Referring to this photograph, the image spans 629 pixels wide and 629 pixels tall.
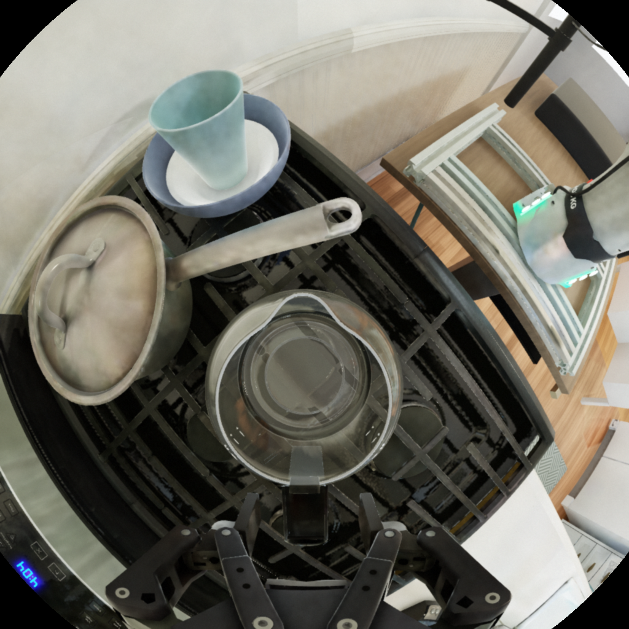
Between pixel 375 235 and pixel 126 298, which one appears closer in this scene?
pixel 126 298

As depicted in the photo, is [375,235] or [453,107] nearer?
[375,235]

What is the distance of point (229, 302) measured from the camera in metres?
0.346

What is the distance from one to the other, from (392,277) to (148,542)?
517mm

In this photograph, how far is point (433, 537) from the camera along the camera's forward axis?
0.083 meters

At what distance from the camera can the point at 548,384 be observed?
1224 millimetres

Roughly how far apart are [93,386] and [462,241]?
540 millimetres

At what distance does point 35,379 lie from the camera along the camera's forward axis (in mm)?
260

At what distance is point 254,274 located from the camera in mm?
286

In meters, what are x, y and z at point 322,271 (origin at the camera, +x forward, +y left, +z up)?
(0.289, -0.009, 0.046)

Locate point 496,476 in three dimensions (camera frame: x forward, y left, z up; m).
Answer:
(0.268, -0.251, -0.223)

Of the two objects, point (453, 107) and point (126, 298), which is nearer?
point (126, 298)

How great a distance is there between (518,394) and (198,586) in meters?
0.542

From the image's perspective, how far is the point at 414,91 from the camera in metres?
0.768

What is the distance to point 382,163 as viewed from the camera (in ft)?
1.381

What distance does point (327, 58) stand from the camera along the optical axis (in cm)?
41.5

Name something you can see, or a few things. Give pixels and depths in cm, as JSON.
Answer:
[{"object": "steel saucepan", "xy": [171, 338], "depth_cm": 23.0}, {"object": "glass coffee carafe", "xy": [293, 365], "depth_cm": 27.5}, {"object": "teal cup", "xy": [189, 123], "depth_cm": 22.0}]

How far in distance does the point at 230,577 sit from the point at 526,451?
190.9cm
